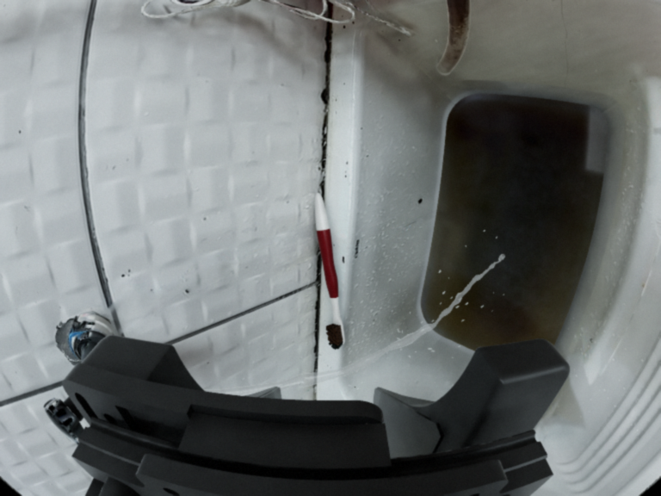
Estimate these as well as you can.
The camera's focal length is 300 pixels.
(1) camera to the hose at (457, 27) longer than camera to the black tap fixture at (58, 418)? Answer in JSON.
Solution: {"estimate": true}
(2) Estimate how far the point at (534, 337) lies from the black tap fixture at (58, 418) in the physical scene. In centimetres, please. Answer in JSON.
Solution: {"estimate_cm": 51.7}
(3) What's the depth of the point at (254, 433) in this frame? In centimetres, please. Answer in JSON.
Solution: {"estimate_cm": 3.5}
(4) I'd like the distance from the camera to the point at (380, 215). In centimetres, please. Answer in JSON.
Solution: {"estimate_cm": 32.1}
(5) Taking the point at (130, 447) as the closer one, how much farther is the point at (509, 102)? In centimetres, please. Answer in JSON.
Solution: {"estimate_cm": 27.1}
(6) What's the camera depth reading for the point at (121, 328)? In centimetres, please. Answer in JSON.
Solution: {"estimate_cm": 18.5}
